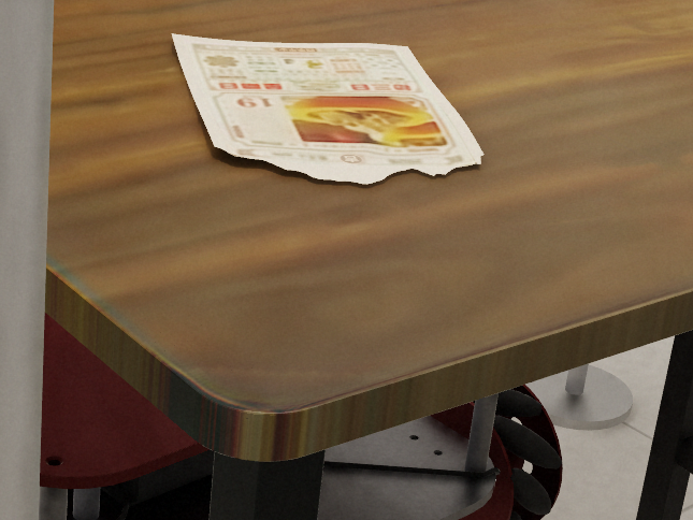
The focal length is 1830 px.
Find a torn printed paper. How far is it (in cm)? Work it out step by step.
Position in the image: (355, 138)
Endpoints: (196, 105), (460, 118)
Span in the image = √((460 − 196)² + (118 − 105)²) = 264 px
Real span ≈ 12.6 cm
Depth = focal length × real span ÷ span in the image = 1830 × 12.6 ÷ 264 = 87.3 cm
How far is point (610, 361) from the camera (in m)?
2.25
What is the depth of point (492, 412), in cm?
164.9
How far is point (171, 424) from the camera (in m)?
1.35
